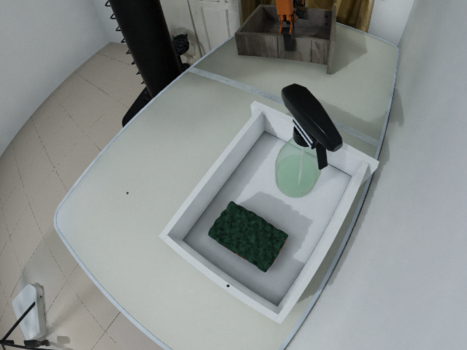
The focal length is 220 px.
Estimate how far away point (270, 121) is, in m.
0.418
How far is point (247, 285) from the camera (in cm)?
32.4
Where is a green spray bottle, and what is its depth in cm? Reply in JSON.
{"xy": [296, 160], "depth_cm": 29.1}
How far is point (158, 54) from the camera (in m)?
0.655
